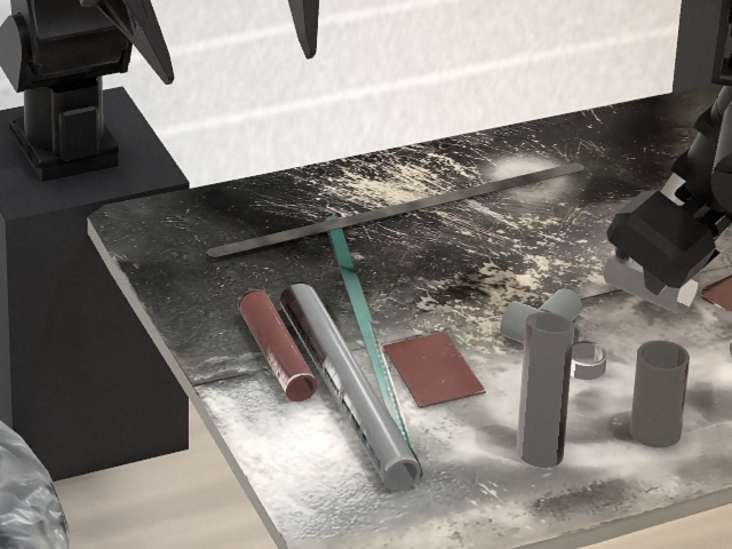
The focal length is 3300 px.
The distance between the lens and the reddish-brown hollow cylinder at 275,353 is 2.19 m.
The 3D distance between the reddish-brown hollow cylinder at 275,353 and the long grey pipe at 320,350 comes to 0.03 m.
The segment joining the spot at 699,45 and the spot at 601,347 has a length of 0.51 m.
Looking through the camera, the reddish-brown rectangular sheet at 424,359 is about 2.21 m away.
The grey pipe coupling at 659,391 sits 2.12 m from the camera.
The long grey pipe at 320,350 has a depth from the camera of 2.19 m.
